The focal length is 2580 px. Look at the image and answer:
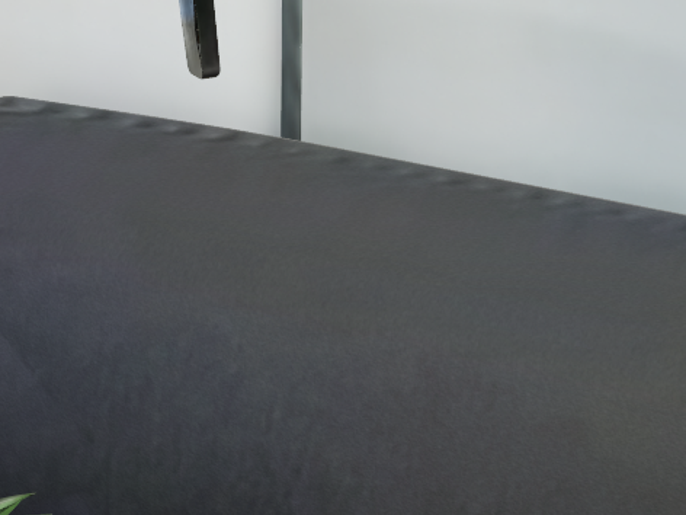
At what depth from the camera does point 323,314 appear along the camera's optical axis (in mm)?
2019

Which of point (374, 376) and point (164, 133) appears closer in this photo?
point (374, 376)

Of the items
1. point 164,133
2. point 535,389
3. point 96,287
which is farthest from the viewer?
point 164,133

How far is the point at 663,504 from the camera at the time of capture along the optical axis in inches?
76.55

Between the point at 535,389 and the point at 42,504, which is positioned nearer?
the point at 535,389

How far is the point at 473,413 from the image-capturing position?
1.982 metres

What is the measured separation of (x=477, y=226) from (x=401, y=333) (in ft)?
0.436

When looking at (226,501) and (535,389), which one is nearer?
(535,389)

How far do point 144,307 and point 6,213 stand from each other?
15.2 cm

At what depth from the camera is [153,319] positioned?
2075 millimetres

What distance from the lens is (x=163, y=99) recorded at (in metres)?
2.342

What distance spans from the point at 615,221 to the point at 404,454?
0.863ft

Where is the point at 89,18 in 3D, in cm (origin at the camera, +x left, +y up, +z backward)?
(23.0, 21.7, -233.6)

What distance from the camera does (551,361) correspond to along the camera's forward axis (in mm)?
1954

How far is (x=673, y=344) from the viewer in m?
1.935

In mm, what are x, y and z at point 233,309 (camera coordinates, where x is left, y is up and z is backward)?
(87, -41, -2045)

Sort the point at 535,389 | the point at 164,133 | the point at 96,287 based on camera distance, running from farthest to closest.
the point at 164,133
the point at 96,287
the point at 535,389

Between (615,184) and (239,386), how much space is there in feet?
1.217

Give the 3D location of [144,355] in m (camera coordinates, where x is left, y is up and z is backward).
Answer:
(0.161, -0.079, -2.086)

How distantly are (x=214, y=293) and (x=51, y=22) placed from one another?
42.0 cm

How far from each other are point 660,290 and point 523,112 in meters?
0.254

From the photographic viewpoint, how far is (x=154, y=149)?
2.210m

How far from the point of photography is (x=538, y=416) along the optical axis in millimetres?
1963
